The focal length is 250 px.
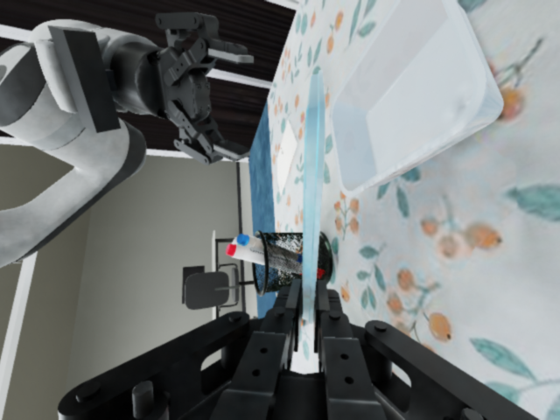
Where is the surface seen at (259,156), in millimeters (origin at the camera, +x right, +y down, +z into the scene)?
(-61, -174, 806)

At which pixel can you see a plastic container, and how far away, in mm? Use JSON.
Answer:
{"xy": [453, 87], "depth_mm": 167}

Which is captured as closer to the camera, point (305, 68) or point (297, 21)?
point (305, 68)

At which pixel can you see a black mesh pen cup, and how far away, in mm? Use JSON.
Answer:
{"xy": [269, 290], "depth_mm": 327}

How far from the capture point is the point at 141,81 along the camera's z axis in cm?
27.3

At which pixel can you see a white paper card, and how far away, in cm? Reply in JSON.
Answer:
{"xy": [287, 157], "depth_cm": 52.3}

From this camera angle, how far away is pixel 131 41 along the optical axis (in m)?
0.295

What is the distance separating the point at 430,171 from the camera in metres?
0.187

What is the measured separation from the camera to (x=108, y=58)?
0.284 meters

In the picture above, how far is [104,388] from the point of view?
0.072 metres

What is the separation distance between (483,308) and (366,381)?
13.8 cm

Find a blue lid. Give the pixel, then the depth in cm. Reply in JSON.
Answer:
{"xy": [313, 115], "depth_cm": 9.0}

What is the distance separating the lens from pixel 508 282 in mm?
135

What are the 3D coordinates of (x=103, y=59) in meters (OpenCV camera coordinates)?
(-0.186, -0.162, 0.281)

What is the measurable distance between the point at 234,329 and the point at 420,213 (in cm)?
17.3

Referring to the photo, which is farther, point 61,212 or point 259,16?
point 259,16

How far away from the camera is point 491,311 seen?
0.472ft

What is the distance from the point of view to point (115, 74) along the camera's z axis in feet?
0.932

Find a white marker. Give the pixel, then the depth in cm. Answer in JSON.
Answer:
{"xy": [234, 252], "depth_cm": 29.7}

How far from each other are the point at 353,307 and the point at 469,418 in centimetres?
24.4

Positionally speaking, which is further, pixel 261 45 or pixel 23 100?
pixel 261 45

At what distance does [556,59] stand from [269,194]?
0.585 metres
